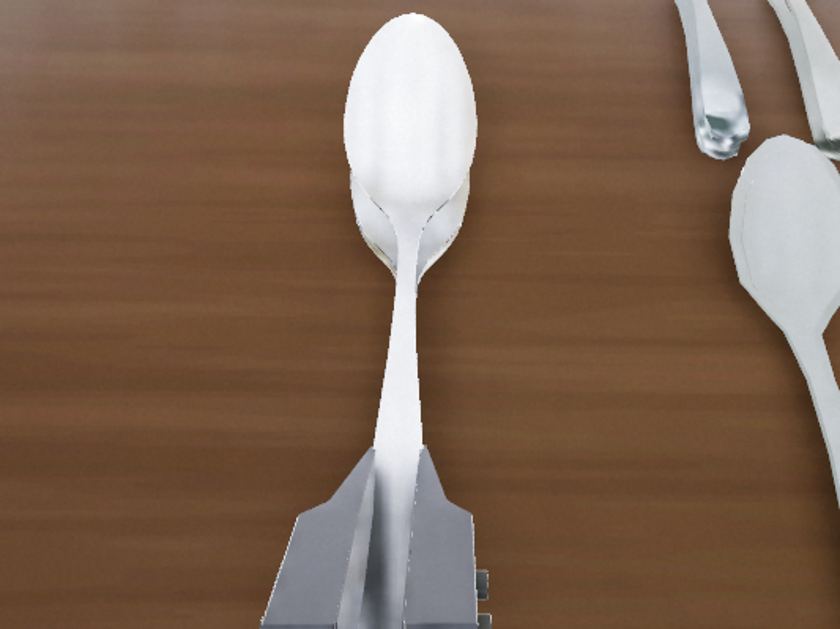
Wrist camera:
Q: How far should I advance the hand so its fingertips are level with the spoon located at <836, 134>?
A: Looks like 125 millimeters.
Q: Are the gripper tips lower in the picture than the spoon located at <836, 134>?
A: Yes.
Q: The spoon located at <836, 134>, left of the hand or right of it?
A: I'm going with right.
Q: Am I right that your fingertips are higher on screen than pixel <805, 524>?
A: Yes.
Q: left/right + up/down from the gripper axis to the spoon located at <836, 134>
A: It's 180 millimeters to the right and 68 millimeters up in the gripper's frame.
